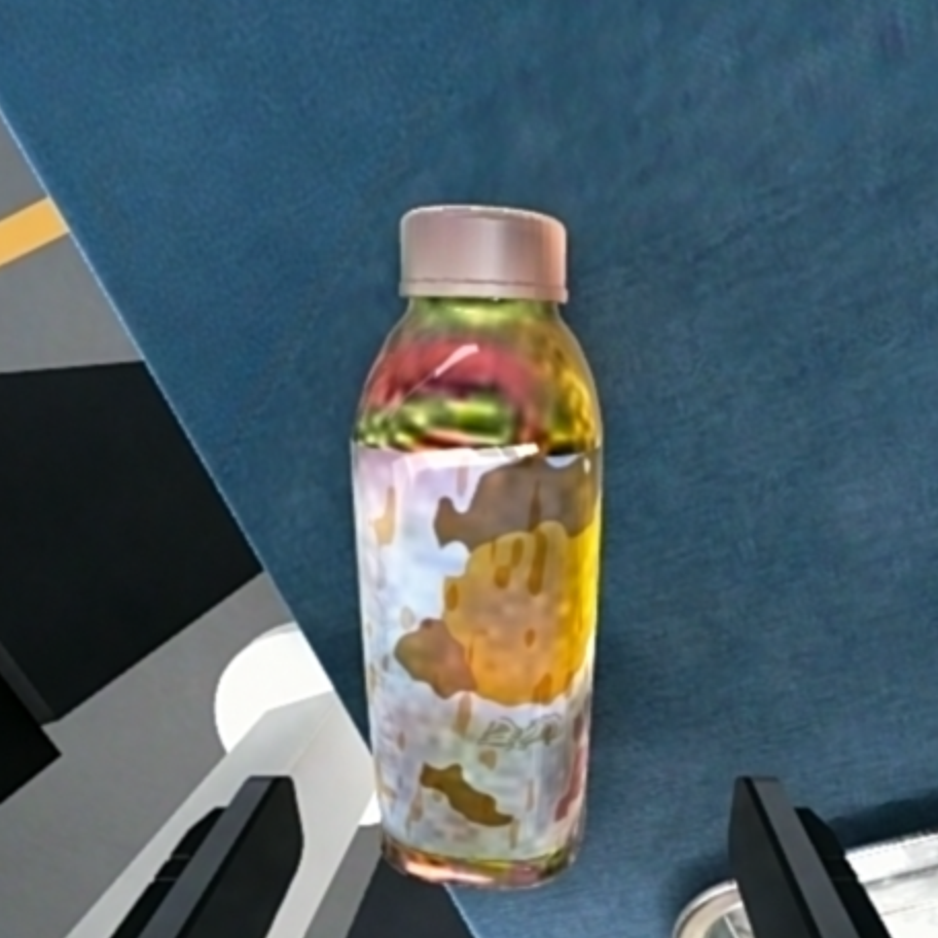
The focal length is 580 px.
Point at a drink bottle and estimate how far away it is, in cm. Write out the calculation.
Position in the image: (463, 809)
Opposite edges: (360, 592), (596, 592)
Apparent size = 596 - 360 = 236 px
Real size ~ 5.6 cm
Distance = focal length * real size / apparent size = 580 * 5.6 / 236 = 13.8 cm
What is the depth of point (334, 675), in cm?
21.4
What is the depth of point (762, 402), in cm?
16.7
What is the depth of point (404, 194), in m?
0.156
